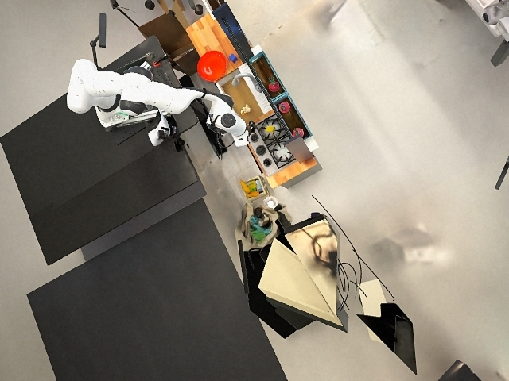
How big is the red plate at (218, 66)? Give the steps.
Physical size ~ 18.1 cm
Edge pixels: (201, 76), (223, 54)
Size in the image = sqrt((223 - 201)**2 + (76 - 54)**2) = 31 px
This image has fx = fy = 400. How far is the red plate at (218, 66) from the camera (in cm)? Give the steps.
Depth = focal length * physical size / size in the image = 400 * 18.1 / 31 = 233.5 cm
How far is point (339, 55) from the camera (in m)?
2.71
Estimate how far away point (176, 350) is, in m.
2.81
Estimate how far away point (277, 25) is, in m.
2.84
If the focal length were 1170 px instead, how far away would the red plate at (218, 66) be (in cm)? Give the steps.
Depth = focal length * physical size / size in the image = 1170 * 18.1 / 31 = 683.1 cm
